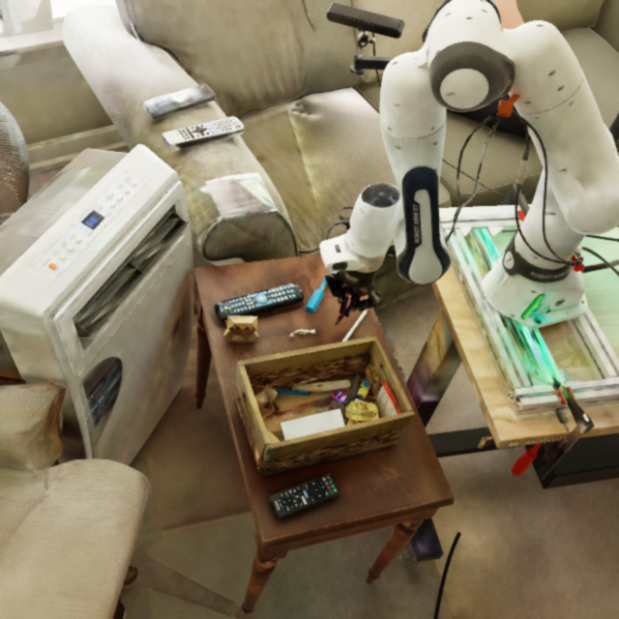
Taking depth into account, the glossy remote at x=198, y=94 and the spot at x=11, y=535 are 1.12m apart.
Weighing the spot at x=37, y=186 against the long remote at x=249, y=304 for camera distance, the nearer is the long remote at x=249, y=304.
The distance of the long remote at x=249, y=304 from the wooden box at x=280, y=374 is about 0.21m.
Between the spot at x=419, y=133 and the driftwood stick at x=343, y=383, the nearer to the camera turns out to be the spot at x=419, y=133.
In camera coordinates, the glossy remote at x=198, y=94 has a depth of 1.84m.
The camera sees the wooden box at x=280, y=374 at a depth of 1.47m.
